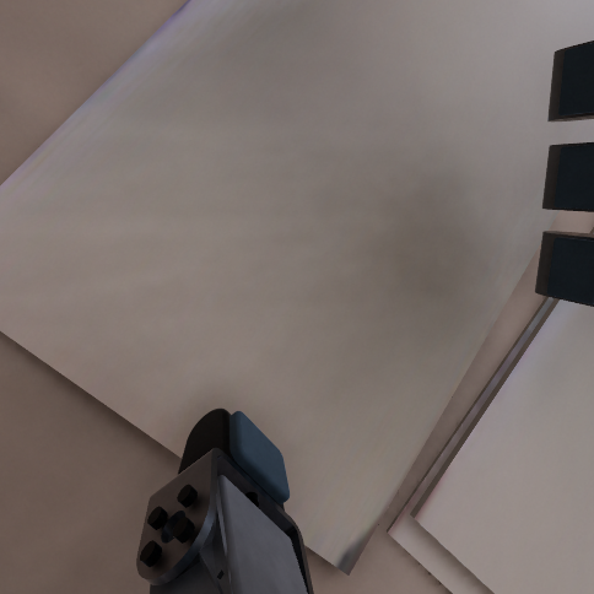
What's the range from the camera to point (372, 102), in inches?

I'd say 6.7 inches.

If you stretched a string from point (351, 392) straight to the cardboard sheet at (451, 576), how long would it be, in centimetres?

The distance is about 8.6 centimetres.

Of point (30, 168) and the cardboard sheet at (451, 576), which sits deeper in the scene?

The cardboard sheet at (451, 576) sits farther back.

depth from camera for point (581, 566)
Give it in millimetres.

That's 198 millimetres.

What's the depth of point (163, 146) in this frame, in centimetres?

Point (163, 146) sits about 14.2 centimetres away.

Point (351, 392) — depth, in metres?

Close to 0.165 metres.

